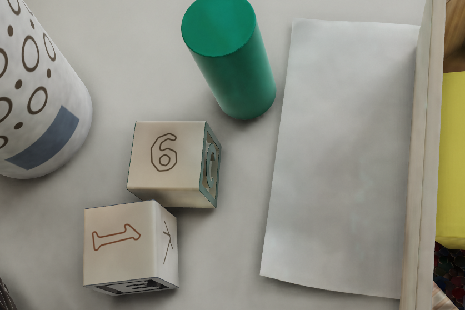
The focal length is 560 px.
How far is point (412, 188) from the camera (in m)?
0.208
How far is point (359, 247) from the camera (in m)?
0.230
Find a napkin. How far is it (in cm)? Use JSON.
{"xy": [314, 243], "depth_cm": 23.1}
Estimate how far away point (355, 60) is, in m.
0.259
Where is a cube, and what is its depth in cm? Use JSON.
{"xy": [183, 159], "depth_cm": 22.5}
